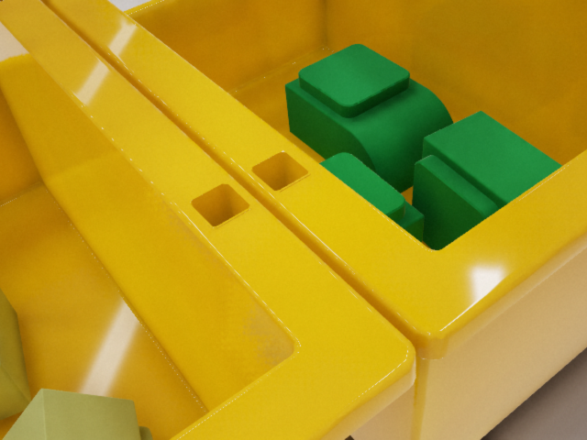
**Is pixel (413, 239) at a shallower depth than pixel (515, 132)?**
Yep

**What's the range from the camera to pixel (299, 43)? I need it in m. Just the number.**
0.250

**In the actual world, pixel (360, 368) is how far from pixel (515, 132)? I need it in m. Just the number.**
0.149

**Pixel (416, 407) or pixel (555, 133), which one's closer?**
pixel (416, 407)

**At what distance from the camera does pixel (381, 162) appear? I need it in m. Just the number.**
0.188

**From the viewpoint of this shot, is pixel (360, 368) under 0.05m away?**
Nope

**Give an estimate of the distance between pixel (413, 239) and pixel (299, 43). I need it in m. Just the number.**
0.184

